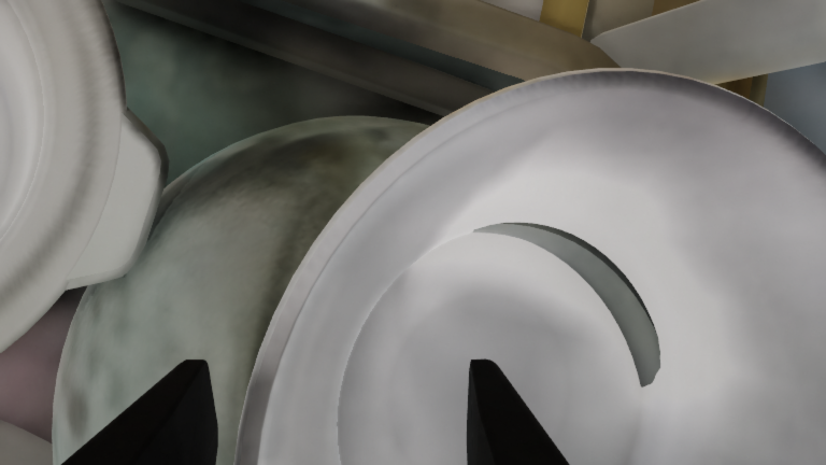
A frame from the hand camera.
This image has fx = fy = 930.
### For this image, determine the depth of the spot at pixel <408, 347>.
approximately 18 centimeters

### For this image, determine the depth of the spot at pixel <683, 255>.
approximately 17 centimeters

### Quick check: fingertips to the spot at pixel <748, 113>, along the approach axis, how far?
approximately 4 centimeters

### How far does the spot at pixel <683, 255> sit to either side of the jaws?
right 6 centimeters

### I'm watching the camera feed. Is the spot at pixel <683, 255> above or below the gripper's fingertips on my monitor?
above

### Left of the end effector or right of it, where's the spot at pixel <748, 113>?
right

